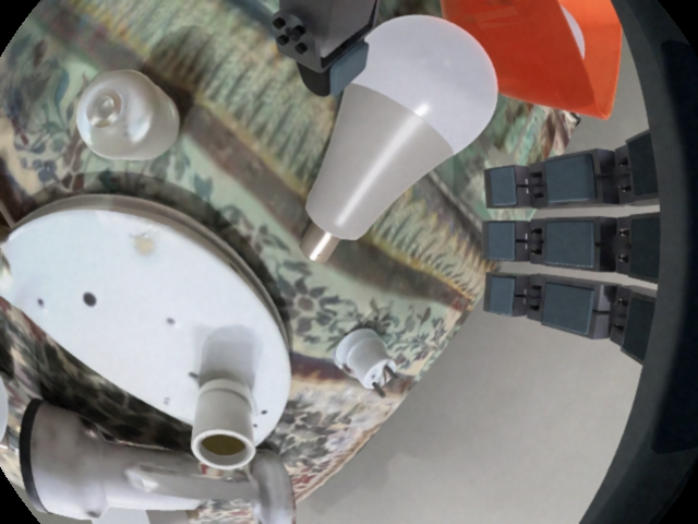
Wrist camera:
What depth does the camera see the white fixture plate seen at <171, 350> at?
a. 91 mm b. 145 mm c. 57 mm d. 232 mm
b.

What distance is there between the white fixture plate seen at <171, 350> and the white light bulb seen at <412, 106>?
a. 890 mm b. 191 mm c. 412 mm
b.

The spot at pixel <341, 344> — depth?
a. 760 mm b. 418 mm c. 230 mm d. 126 mm
c.

Nearer to camera: the white plug adapter seen at <356, 348>, or the small white bulb socket seen at <109, 127>?
a. the white plug adapter b. the small white bulb socket
b.

Estimate how far from the lens the white light bulb seen at <412, 106> is.
a. 39 mm b. 108 mm c. 65 mm d. 181 mm
b.

Which is nearer to us in this shot, the white spotlight fixture seen at <179, 479> or the spot at pixel <569, 171>?
a. the spot at pixel <569, 171> b. the white spotlight fixture seen at <179, 479>
a.

